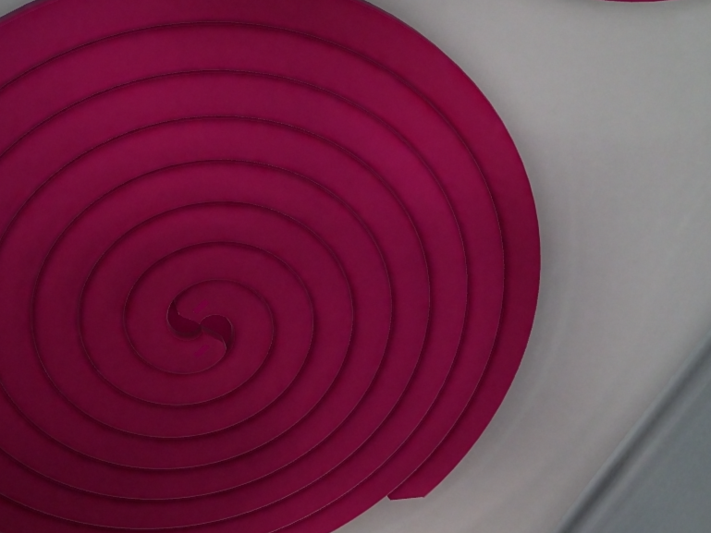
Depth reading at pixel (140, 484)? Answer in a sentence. Looking through the camera, pixel (140, 484) is about 18.1 cm away.
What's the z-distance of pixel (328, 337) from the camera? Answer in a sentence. The range from the camera to pixel (328, 337) is 17.6 cm.
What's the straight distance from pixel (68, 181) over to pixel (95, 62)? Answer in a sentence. The estimated distance from pixel (95, 62) to pixel (68, 181) is 1.9 cm.
